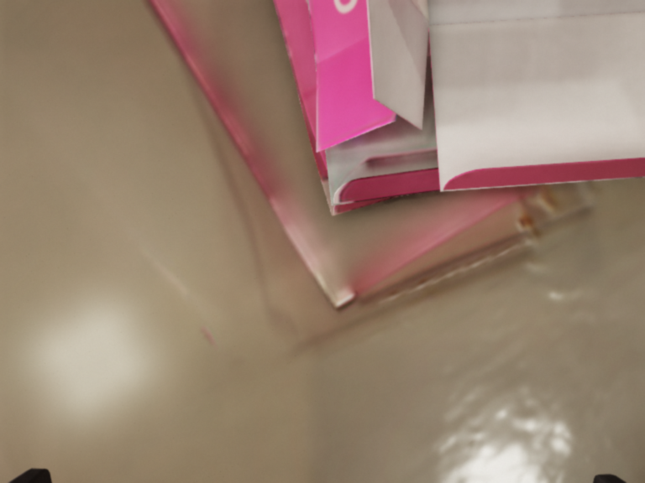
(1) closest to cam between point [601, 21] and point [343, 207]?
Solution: Point [601, 21] is closer.
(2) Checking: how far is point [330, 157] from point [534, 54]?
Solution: Straight line: 69 millimetres.
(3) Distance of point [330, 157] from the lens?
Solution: Estimated at 206 millimetres.
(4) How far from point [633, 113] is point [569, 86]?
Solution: I get 19 millimetres.
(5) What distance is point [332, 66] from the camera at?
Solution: Somewhere near 200 millimetres.
